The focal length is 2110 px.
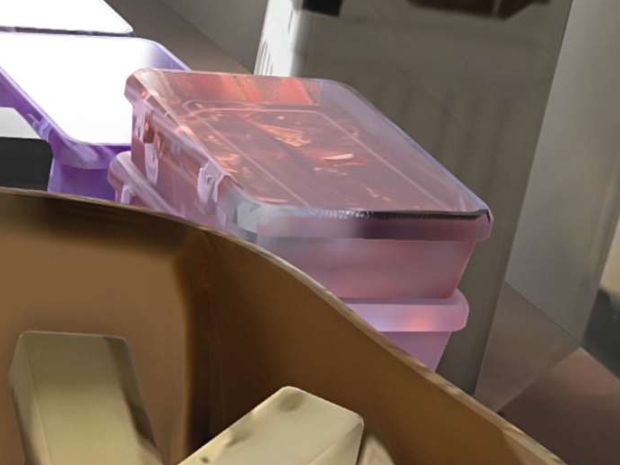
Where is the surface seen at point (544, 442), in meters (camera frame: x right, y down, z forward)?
(0.300, 0.270, 2.706)

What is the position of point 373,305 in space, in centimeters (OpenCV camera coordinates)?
(2.6, 3.0, 86.9)

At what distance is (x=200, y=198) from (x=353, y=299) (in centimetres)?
7.6

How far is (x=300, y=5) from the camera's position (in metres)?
2.479

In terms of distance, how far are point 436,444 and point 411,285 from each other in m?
0.249

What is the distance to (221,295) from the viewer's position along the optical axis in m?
0.715

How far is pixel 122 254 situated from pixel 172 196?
200mm

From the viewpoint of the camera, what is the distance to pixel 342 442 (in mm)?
640

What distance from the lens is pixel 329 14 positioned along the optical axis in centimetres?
245.2

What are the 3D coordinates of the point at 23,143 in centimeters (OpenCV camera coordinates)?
(-11.5, -3.6, 84.5)

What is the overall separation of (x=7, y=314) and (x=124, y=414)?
0.064m

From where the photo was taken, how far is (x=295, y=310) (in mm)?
690

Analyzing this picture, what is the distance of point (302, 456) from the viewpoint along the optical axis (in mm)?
623

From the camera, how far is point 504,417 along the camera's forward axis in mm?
2752

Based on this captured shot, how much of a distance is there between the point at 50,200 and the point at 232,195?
0.148 metres

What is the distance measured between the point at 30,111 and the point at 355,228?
0.230 meters

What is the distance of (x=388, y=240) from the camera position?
0.861m

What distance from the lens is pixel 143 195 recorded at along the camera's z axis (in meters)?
0.933
